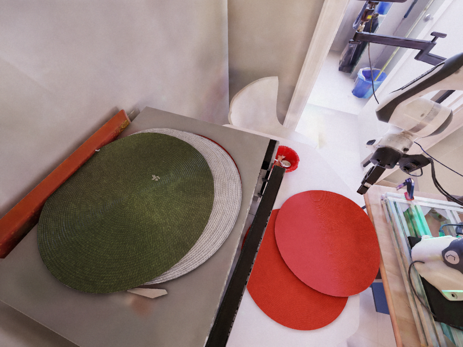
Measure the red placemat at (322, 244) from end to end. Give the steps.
Actual span ~ 36.9 cm
Endpoints: (281, 255), (375, 231)
Apparent span = sqrt((375 - 281)**2 + (255 - 231)**2) = 97 px
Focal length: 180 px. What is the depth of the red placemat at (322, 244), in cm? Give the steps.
Depth = focal length * actual span / apparent span = 180 * 36.9 / 97 = 68.5 cm
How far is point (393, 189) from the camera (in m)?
0.759
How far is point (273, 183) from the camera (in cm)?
44.6
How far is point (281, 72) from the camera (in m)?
1.139
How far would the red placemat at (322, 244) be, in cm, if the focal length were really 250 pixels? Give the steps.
Depth = focal length * actual span / apparent span = 250 * 36.9 / 97 = 95.1 cm
